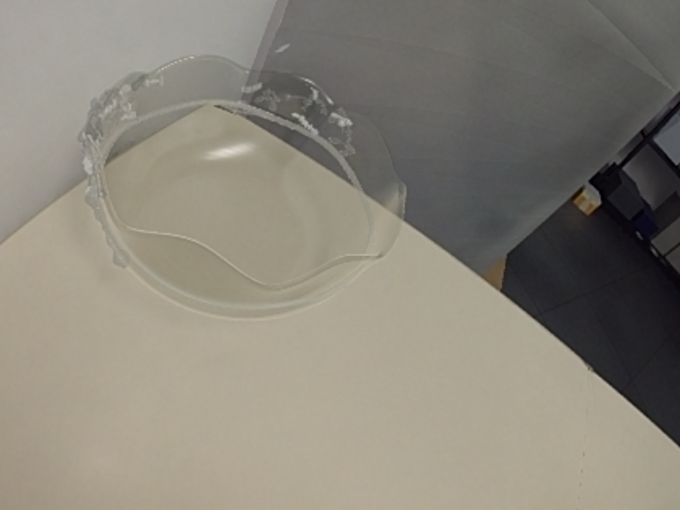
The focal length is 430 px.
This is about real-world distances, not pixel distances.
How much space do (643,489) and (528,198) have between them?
2.043 ft

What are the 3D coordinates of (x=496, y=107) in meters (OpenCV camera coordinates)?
(0.208, -0.199, 0.532)

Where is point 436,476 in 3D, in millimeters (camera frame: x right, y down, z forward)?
(54, 119, 210)

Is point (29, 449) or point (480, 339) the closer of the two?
point (29, 449)

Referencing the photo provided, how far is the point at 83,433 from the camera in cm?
15.2

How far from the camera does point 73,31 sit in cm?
16.1

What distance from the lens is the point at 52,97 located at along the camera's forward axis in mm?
175

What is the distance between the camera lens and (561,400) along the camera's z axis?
29.0 centimetres

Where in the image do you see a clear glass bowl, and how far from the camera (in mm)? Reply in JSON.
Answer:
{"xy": [182, 187], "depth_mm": 251}

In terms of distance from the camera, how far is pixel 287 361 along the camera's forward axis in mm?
217

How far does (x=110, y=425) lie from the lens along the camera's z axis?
0.160m

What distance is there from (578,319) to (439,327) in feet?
6.193

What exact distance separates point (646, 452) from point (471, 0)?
466mm

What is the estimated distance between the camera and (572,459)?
25.9 centimetres

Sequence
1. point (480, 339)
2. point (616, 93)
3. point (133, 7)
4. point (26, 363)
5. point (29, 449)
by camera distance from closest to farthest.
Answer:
point (29, 449) < point (26, 363) < point (133, 7) < point (480, 339) < point (616, 93)

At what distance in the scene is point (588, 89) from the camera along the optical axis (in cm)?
55.3

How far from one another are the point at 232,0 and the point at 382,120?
0.254 metres

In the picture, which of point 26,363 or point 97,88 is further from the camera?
point 97,88
